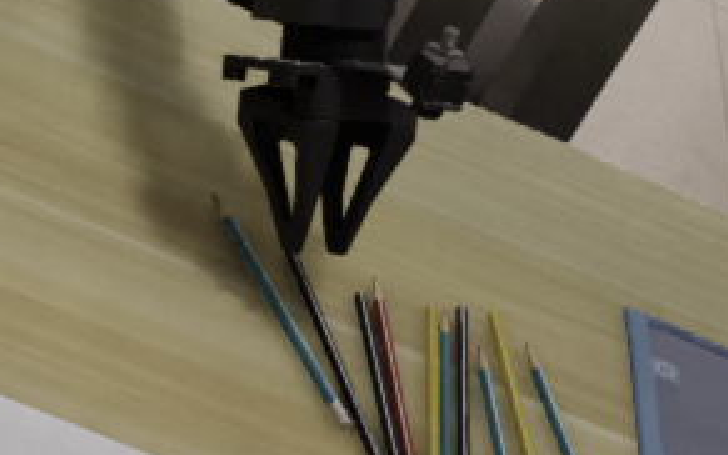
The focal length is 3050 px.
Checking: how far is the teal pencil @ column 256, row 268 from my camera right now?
1.66 m
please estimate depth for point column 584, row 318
1.78 m
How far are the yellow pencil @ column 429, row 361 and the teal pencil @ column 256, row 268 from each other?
0.11 m
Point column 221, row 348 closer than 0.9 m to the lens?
Nope
